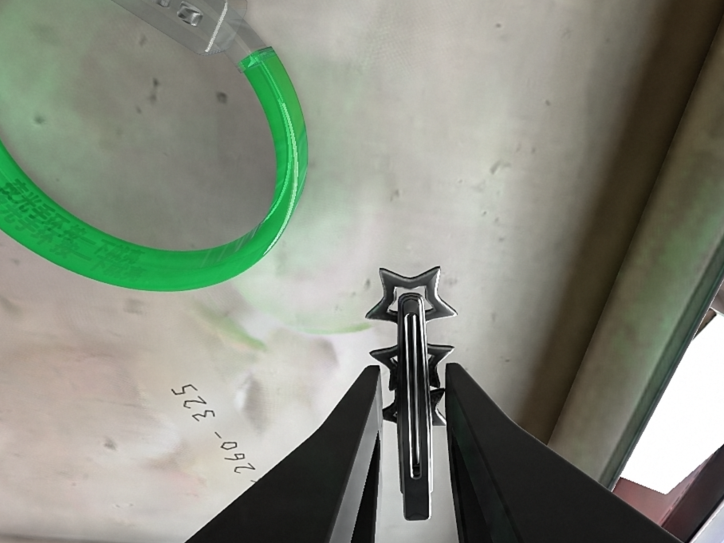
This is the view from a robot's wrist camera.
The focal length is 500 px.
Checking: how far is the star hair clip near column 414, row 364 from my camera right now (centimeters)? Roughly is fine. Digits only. 11
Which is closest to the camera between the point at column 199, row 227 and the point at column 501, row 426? point at column 501, row 426
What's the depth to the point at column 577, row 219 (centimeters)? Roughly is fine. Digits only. 13
